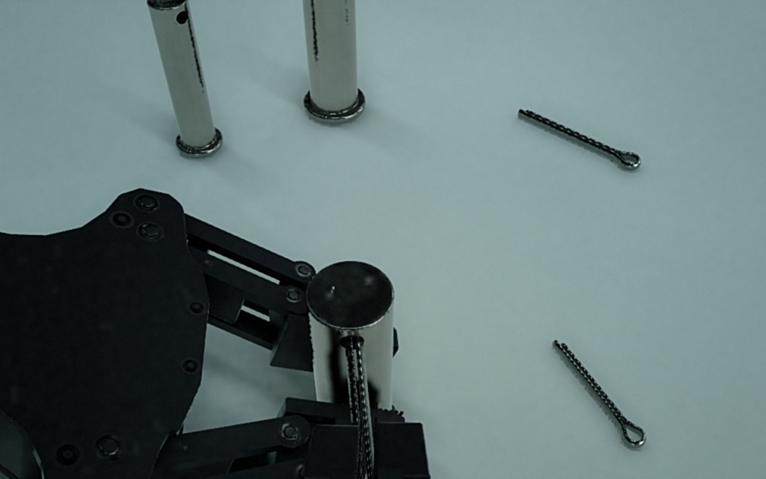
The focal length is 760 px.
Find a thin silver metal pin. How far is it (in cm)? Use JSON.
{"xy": [169, 15], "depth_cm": 24.9}
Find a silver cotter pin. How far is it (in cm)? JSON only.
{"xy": [364, 399], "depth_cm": 15.2}
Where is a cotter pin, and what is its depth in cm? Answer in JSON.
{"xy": [609, 409], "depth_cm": 21.6}
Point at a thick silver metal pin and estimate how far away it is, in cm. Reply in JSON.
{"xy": [337, 39], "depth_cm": 28.1}
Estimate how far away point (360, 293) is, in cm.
16.5
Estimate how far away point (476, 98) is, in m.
0.32
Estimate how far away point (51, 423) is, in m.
0.15
